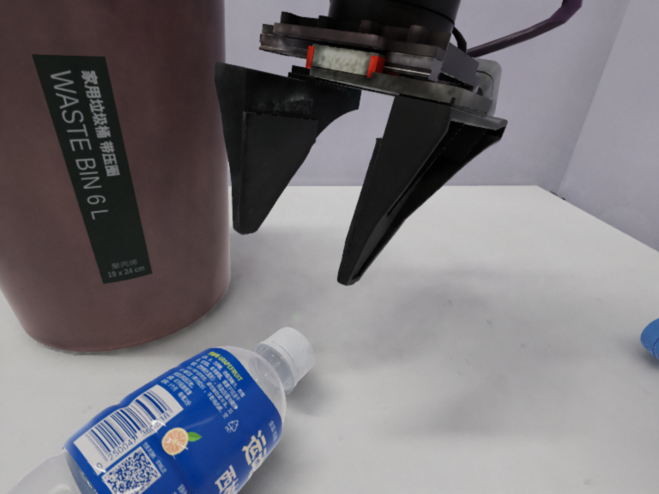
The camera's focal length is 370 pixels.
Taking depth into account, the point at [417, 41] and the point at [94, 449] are 18.1 centimeters apart.
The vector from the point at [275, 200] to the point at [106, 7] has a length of 11.3 centimeters.
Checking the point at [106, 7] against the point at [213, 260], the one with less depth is the point at [106, 7].
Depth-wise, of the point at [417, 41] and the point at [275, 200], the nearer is the point at [417, 41].
